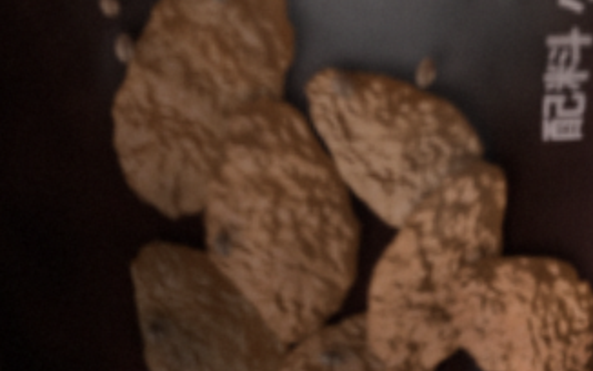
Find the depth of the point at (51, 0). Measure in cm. The depth is 11.6 cm.
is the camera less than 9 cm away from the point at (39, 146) no
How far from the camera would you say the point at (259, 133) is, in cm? Roughly 11.4 cm from the viewpoint.
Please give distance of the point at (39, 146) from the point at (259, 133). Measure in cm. Roughly 2.7 cm in a straight line.
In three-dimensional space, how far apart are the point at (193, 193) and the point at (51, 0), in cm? Straight line: 2.6 cm.
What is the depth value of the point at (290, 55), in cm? Its depth is about 11.1 cm.
